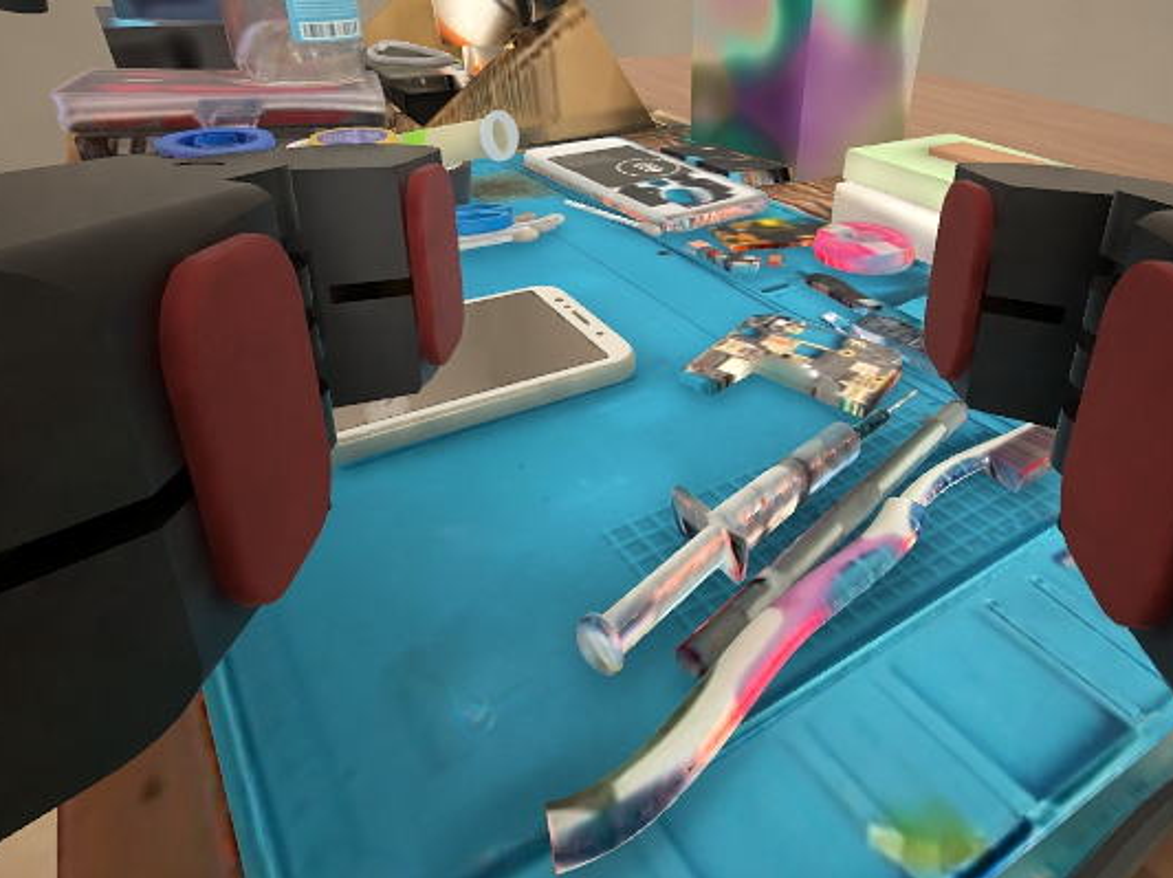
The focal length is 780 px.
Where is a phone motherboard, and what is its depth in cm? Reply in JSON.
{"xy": [846, 359], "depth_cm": 27.3}
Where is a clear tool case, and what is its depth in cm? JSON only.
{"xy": [174, 104], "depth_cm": 40.7}
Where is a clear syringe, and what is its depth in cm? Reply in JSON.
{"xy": [784, 491], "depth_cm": 19.6}
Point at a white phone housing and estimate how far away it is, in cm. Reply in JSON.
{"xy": [604, 163], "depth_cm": 45.2}
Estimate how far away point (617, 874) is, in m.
0.130
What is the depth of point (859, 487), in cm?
20.6
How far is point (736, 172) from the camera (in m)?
0.446
